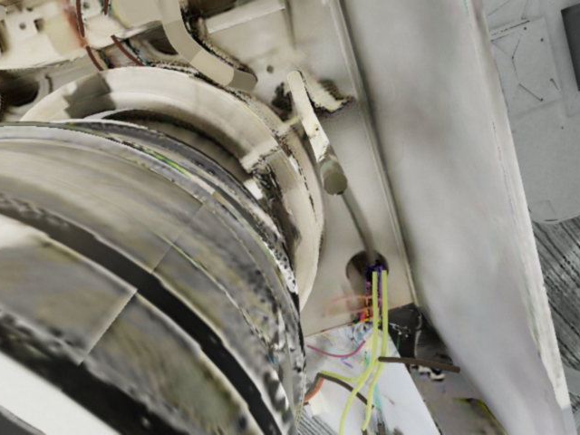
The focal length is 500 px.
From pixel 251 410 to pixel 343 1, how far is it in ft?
0.831

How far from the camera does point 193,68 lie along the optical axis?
318mm

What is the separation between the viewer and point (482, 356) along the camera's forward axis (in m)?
0.227

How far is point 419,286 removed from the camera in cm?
33.2

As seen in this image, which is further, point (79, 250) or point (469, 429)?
point (469, 429)

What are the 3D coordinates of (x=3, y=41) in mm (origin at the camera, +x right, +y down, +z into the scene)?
(-158, -97, 277)

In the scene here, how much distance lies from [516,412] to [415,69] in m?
0.144

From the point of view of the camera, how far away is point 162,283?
8.1 cm

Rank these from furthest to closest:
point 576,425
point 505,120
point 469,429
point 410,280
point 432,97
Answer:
point 576,425 → point 410,280 → point 469,429 → point 432,97 → point 505,120

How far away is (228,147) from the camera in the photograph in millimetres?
277

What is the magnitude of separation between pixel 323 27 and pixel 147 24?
0.351ft

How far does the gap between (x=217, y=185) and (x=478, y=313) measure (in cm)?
12.2

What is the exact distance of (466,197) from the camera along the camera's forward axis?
17.9 centimetres

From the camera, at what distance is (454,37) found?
0.144 m

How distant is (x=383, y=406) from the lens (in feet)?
1.365

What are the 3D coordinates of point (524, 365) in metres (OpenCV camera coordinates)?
(0.082, 0.052, 0.174)

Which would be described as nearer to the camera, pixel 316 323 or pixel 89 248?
pixel 89 248

